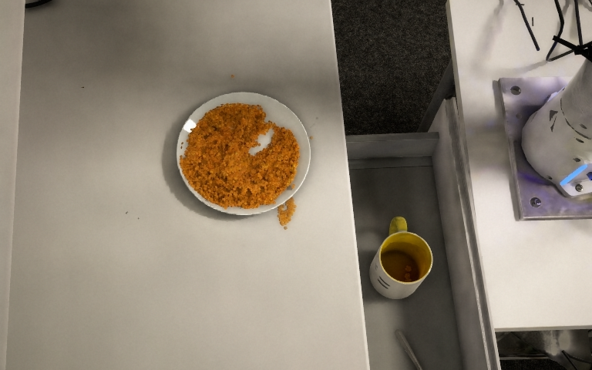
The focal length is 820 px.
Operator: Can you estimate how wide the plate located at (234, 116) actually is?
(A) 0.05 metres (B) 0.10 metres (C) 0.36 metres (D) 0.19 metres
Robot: (D)
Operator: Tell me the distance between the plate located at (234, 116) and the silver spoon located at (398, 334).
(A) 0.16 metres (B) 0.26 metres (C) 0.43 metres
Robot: (C)
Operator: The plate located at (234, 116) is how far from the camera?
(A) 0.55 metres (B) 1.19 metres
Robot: (B)
